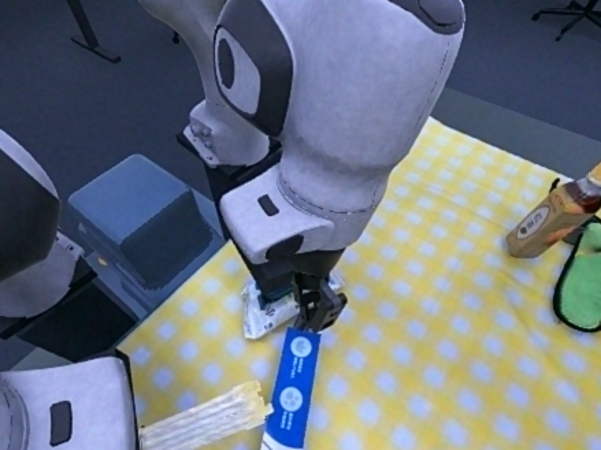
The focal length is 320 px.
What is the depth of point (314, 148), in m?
0.202
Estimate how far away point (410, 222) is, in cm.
64.7
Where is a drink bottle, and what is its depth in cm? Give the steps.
Location: (526, 238)
Opposite edges: (543, 198), (569, 232)
Apparent span = √((569 - 543)² + (232 - 198)²) = 43 px
Physical span ≈ 6.8 cm
Distance from the camera = focal length × physical span / apparent span = 320 × 6.8 / 43 = 50.6 cm
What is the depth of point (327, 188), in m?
0.220
